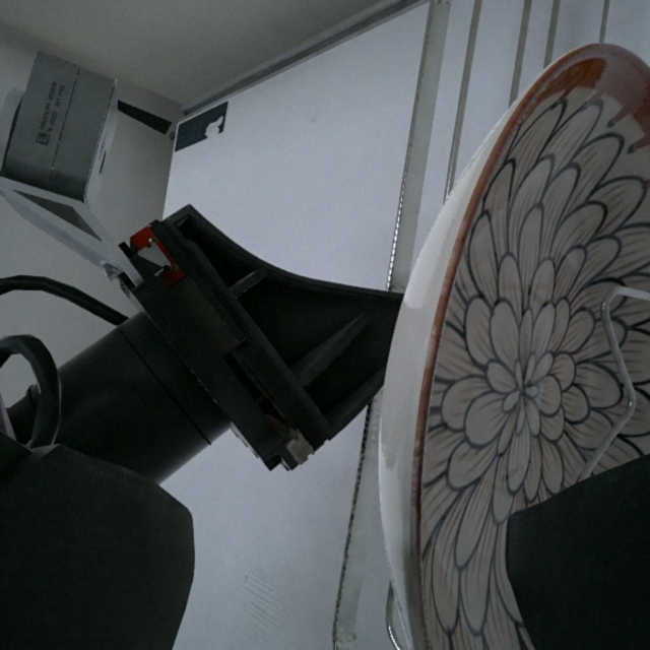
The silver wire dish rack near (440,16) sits 0.252 metres from the camera.
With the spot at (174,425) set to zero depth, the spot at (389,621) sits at 0.066 metres.
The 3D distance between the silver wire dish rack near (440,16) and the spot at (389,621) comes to 0.280 metres.
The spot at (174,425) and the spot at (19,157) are 0.096 metres apart.
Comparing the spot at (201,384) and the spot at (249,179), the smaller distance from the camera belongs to the spot at (201,384).
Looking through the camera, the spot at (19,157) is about 0.163 metres away.
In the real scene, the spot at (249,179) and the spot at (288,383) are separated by 0.392 metres, point to point.
